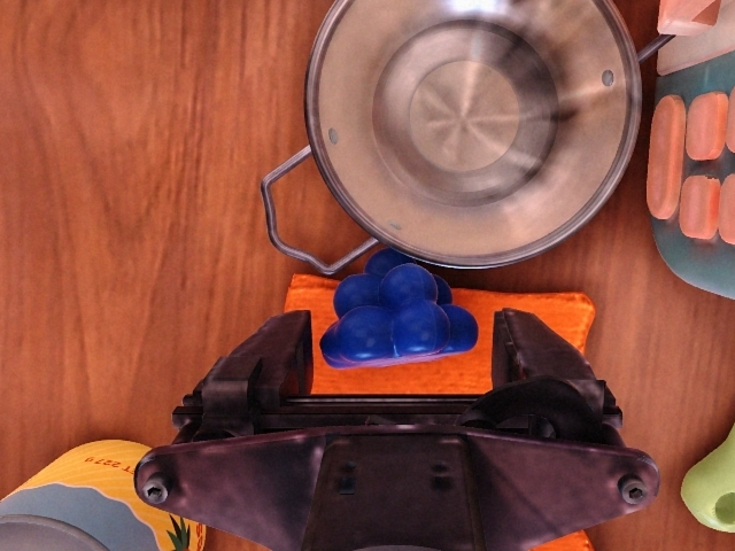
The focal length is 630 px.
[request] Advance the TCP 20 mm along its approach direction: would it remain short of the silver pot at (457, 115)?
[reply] yes
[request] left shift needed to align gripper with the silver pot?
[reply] no
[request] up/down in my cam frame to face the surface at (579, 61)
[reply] up
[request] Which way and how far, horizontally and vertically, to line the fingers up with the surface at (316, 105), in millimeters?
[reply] 25 mm to the left; 68 mm up
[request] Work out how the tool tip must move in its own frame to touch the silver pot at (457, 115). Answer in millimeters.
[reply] 18 mm to the right; 63 mm up; 47 mm forward
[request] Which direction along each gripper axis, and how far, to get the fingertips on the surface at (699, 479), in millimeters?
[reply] 101 mm to the right; 55 mm down; 14 mm forward
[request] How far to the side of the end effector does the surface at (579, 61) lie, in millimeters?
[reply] 55 mm to the right
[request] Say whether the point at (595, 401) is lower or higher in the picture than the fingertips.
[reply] lower
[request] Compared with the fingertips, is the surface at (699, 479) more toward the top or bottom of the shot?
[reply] bottom
